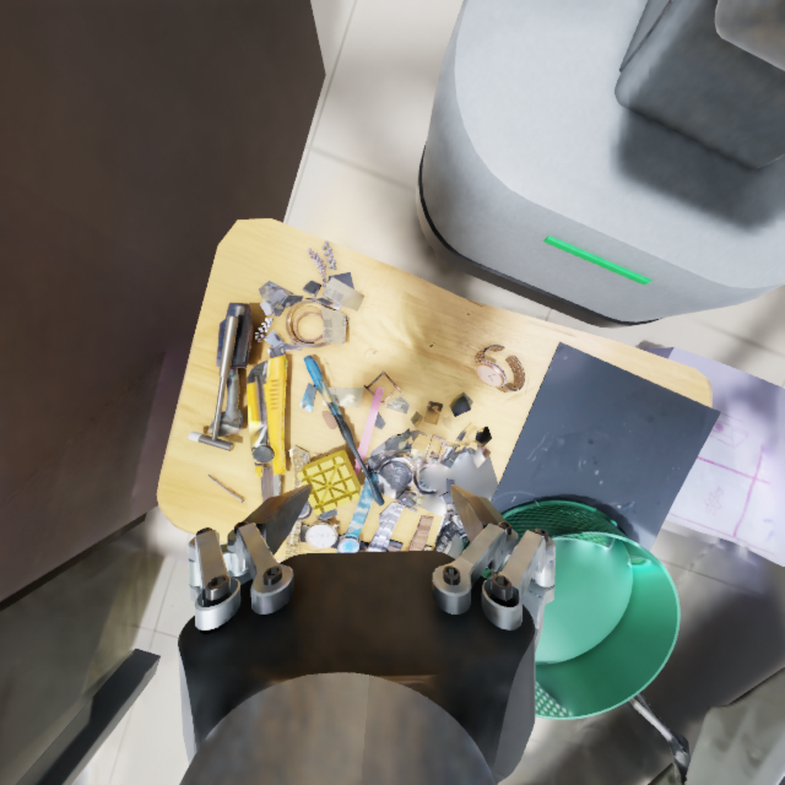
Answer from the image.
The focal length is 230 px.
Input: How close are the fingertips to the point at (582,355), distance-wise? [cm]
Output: 29.9 centimetres.
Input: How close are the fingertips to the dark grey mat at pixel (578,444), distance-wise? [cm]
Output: 28.6 centimetres.
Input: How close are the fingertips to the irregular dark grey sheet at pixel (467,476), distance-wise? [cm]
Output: 17.6 centimetres.
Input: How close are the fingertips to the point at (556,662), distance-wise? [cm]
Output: 44.3 centimetres.
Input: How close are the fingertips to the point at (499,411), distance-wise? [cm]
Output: 19.9 centimetres.
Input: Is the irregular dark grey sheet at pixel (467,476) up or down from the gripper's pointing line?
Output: Down.
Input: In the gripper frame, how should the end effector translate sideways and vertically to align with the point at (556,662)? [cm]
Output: Right 24.9 centimetres, then down 33.3 centimetres.
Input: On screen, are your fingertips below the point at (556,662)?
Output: No.
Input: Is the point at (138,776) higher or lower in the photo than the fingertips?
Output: Lower.
